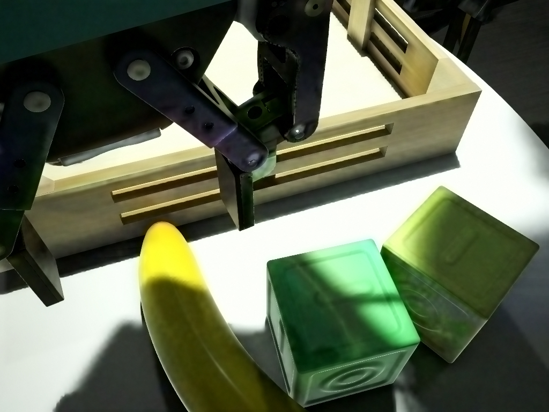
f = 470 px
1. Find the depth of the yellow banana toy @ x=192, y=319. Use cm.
About 21.3cm
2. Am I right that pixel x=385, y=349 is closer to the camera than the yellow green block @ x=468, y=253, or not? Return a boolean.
True
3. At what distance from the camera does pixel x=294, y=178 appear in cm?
About 30.0cm
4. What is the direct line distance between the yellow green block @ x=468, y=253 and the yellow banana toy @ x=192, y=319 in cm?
About 13.2cm
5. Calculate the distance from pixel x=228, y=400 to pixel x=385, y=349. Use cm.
About 6.8cm
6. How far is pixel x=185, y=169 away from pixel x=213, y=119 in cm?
About 12.6cm
